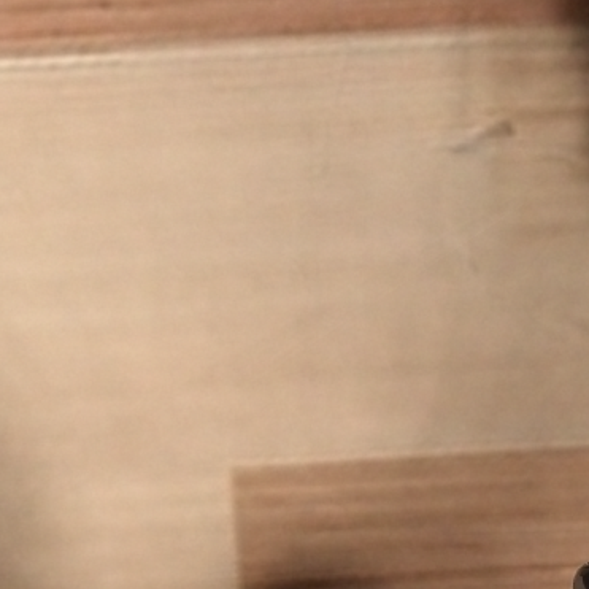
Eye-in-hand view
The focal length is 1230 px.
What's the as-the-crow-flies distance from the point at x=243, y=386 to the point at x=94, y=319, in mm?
Around 23 millimetres, point to point.

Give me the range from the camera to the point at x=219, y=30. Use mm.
Depth: 168 millimetres.

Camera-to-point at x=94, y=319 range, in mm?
It's roughly 175 millimetres from the lens.

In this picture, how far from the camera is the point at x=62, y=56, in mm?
Looks like 168 millimetres.

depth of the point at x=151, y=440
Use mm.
Close to 177 millimetres.

